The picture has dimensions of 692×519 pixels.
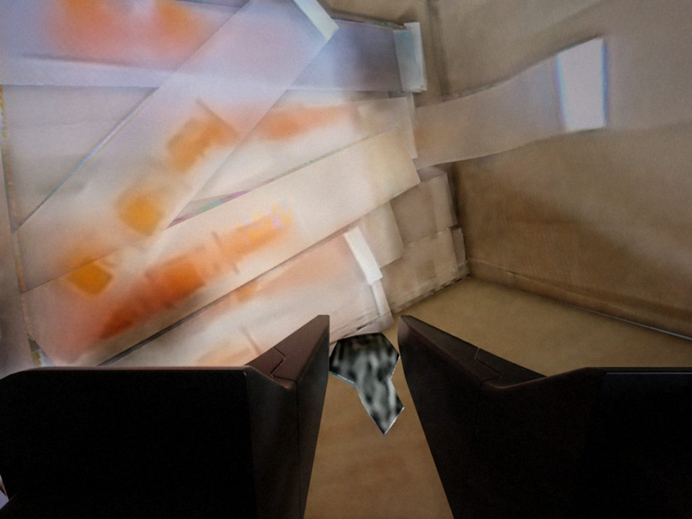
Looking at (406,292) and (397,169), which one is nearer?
(397,169)

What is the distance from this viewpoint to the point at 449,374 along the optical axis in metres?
0.07

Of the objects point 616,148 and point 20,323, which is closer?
point 20,323

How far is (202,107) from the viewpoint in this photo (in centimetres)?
16.6

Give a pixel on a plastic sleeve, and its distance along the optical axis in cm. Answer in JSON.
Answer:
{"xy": [78, 213], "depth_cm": 14.6}

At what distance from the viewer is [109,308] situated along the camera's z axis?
0.15m

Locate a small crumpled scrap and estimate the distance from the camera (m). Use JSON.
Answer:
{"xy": [374, 385], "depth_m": 0.100}

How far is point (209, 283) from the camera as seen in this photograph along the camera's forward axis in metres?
0.17

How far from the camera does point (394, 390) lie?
0.10 metres

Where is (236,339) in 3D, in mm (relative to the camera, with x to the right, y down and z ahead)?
(-66, 48, 182)

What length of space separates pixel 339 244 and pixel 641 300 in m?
0.18

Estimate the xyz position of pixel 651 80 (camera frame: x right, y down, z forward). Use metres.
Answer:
(0.148, -0.086, 0.145)

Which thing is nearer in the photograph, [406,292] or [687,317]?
[687,317]

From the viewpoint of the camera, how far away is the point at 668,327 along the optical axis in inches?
6.25

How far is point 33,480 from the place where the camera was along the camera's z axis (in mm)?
35

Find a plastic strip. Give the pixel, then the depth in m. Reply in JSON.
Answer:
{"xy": [95, 328], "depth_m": 0.149}

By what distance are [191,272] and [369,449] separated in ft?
0.42

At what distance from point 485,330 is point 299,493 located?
17.3 centimetres

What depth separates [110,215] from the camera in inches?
5.95

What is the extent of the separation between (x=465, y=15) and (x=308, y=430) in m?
0.28
